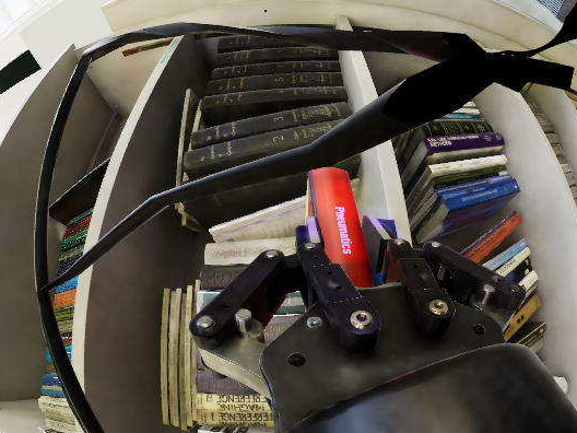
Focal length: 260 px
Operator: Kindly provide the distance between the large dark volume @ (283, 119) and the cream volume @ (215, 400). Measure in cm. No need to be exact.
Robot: roughly 46 cm
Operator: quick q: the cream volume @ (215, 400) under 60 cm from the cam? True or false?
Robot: true
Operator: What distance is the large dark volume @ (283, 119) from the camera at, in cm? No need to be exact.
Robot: roughly 41 cm
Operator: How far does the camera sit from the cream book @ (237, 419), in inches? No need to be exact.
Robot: roughly 12 in
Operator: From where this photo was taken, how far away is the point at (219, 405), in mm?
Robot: roughly 308 mm
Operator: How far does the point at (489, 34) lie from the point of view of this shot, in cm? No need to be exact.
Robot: roughly 42 cm
